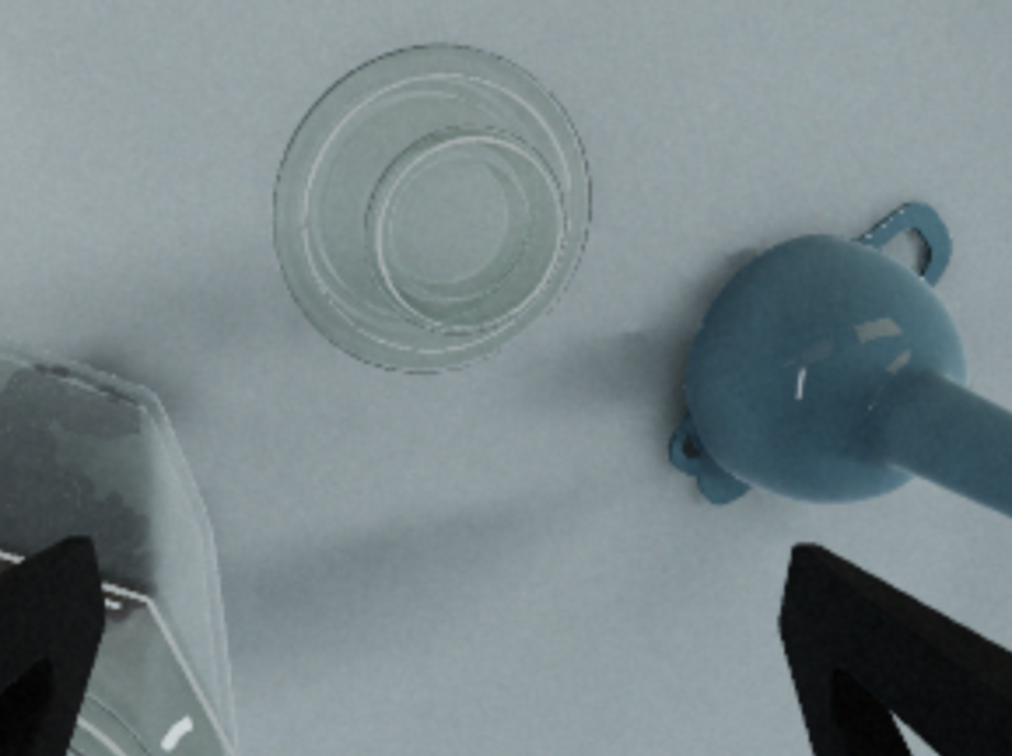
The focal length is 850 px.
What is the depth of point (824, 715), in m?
0.098
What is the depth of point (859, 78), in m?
0.302
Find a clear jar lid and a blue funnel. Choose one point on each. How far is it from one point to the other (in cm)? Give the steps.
Clear jar lid: pixel (477, 187), depth ~ 21.9 cm
Blue funnel: pixel (786, 411), depth ~ 27.9 cm
Difference across the image ~ 12.4 cm
Depth difference = 27.9 - 21.9 = 6.0 cm
Distance = sqrt(difference across the image**2 + depth difference**2) = sqrt(12.4**2 + 6.0**2) = 13.8 cm
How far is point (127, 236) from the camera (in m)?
0.243
